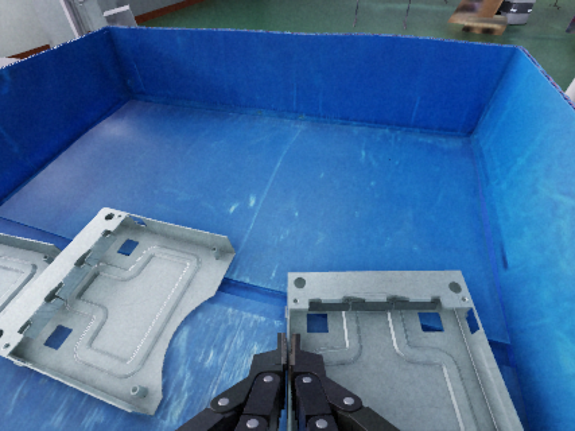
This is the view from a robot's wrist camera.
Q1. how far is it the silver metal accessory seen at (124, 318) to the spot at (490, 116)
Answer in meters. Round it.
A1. 0.37 m

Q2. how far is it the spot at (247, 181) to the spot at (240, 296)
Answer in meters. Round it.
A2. 0.12 m

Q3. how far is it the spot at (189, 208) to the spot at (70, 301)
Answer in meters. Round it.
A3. 0.11 m

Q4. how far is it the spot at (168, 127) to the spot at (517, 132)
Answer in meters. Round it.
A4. 0.36 m

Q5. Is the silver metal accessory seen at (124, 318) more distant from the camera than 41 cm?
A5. no

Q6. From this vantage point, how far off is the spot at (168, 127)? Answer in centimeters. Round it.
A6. About 36 cm.

